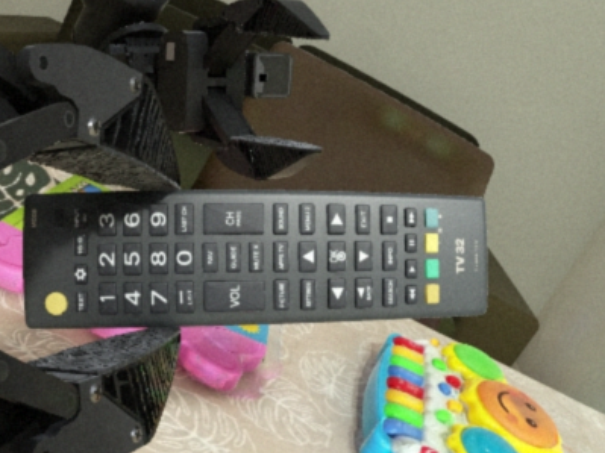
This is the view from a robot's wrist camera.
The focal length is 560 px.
[request] what's the real distance the colourful toy piano near <470, 420> to pixel <525, 432>
[cm]
[reply] 4.9 centimetres
[request] how far away is the colourful toy piano near <470, 420> from the camera in this shot
[cm]
[reply] 43.9 centimetres
[request] Which would the camera see as farther away: pixel <52, 234> or pixel <432, 441>?
[reply] Pixel <432, 441>
[request] Which of pixel <516, 421> and pixel <2, 118> is at the front, depth-wise?
[reply] Pixel <2, 118>
[request] please estimate depth for pixel <234, 244>
[cm]
[reply] 19.2 centimetres
[request] Work out how far pixel <525, 432> is from the camera's viewpoint. [cm]
[reply] 42.6 centimetres
[request] Let me know the depth of pixel <387, 297>. [cm]
[reply] 20.1 centimetres
[request] I'm wondering how far pixel <2, 118> is from pixel <234, 244>. [cm]
[reply] 9.8 centimetres
